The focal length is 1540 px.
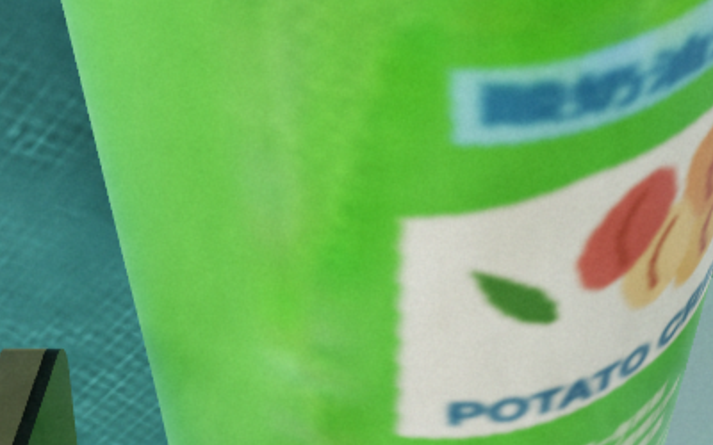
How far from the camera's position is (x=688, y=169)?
131 millimetres

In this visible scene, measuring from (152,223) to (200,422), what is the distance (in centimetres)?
3.3

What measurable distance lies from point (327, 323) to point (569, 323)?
0.02 m

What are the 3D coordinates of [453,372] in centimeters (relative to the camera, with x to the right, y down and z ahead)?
(0.9, 1.4, 14.1)

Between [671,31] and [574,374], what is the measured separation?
0.04 metres

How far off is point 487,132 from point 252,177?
0.02 metres

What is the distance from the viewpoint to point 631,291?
0.14 m

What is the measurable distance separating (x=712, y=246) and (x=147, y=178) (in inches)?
2.19

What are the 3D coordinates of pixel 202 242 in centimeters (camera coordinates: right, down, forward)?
(-1.4, 0.2, 13.8)

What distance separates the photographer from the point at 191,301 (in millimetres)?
148

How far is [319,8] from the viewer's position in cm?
10.7

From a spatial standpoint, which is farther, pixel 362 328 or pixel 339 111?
pixel 362 328

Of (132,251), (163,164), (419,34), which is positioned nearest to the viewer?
(419,34)

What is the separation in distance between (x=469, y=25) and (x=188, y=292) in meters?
0.05

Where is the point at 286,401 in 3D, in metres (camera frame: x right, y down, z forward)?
(-0.007, 0.018, 0.151)

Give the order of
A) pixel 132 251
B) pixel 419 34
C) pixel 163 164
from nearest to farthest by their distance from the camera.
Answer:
pixel 419 34 → pixel 163 164 → pixel 132 251

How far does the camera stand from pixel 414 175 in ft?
0.39

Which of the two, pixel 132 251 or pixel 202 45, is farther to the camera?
pixel 132 251

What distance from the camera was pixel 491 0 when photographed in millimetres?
105

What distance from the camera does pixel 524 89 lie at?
0.11 m

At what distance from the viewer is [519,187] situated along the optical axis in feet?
0.40

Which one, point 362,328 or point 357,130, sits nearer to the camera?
point 357,130

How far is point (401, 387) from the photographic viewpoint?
143 millimetres
